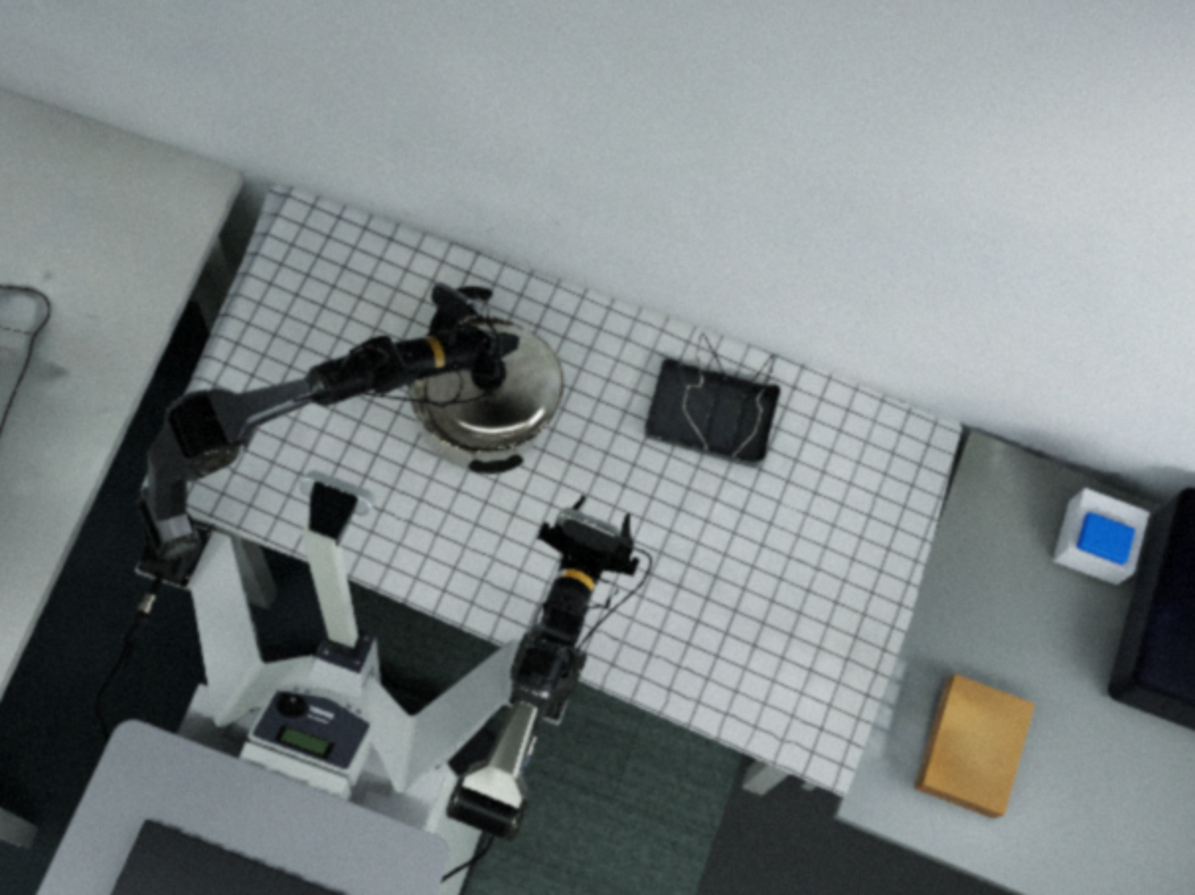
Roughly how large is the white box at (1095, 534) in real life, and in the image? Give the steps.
Actual size ≈ 12.6 cm
Edges: (1062, 522), (1139, 550)
Size in the image = √((1139 - 1062)² + (550 - 522)²) = 82 px
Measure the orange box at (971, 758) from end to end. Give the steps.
Actual size ≈ 18.7 cm
Edges: (958, 805), (992, 687)
Size in the image = √((992 - 958)² + (805 - 687)²) = 123 px
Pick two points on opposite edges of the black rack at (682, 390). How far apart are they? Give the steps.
Actual size ≈ 19.7 cm
Edges: (658, 381), (773, 414)
Size in the image = √((773 - 658)² + (414 - 381)²) = 120 px
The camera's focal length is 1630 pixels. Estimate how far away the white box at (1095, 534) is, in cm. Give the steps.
Distance = focal length · actual size / size in the image = 1630 · 12.6 / 82 = 250.5 cm
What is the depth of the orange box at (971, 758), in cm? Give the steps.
Distance = focal length · actual size / size in the image = 1630 · 18.7 / 123 = 247.8 cm
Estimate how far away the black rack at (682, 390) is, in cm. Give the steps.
Distance = focal length · actual size / size in the image = 1630 · 19.7 / 120 = 267.6 cm
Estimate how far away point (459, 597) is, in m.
2.515
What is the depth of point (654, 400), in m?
2.646
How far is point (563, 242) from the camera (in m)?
2.580
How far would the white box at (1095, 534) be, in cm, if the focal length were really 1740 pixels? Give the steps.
Distance = focal length · actual size / size in the image = 1740 · 12.6 / 82 = 267.4 cm
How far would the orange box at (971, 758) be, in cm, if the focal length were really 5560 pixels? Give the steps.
Distance = focal length · actual size / size in the image = 5560 · 18.7 / 123 = 845.3 cm
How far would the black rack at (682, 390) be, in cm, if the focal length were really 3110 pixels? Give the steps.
Distance = focal length · actual size / size in the image = 3110 · 19.7 / 120 = 510.6 cm
